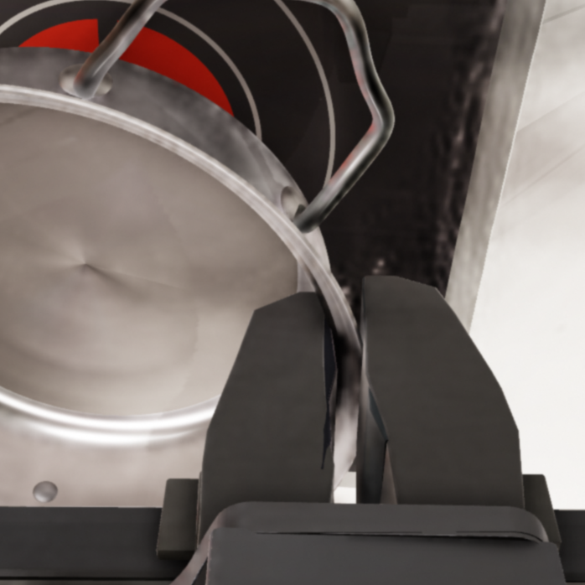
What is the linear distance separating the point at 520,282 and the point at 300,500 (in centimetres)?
12.1

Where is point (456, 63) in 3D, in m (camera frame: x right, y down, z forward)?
(0.031, -0.044, 0.183)

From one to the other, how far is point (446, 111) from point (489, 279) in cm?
4.7

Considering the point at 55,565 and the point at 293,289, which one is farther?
the point at 293,289

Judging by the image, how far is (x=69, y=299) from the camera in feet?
0.572

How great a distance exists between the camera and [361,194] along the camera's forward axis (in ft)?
0.662

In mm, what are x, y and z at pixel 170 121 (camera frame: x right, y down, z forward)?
(-16, -23, 129)

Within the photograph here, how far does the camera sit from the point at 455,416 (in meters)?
0.118

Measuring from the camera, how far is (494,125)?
7.52 inches

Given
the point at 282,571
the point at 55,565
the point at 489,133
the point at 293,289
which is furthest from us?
the point at 489,133

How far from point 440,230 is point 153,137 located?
9.8cm

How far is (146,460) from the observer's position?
190mm

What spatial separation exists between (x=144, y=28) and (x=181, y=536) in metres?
0.101

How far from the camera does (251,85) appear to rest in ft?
0.611

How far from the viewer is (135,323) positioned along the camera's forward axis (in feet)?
0.579

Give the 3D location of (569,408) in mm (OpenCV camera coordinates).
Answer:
(69, 29, 246)

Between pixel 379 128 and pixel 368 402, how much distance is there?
0.034 m

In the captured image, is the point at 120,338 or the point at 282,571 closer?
the point at 282,571

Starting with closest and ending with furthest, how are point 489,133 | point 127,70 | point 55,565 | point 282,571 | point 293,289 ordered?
point 282,571, point 55,565, point 127,70, point 293,289, point 489,133

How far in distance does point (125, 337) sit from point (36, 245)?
0.079ft

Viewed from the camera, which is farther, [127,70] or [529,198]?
[529,198]

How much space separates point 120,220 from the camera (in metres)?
0.162

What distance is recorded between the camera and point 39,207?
162 millimetres
